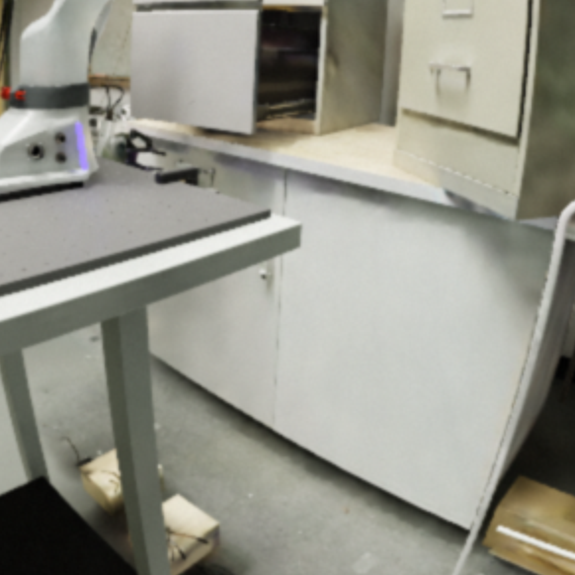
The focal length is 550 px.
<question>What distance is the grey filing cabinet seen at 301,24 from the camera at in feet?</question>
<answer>5.8</answer>
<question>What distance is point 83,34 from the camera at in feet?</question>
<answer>2.3</answer>
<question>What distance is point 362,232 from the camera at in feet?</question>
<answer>3.7</answer>
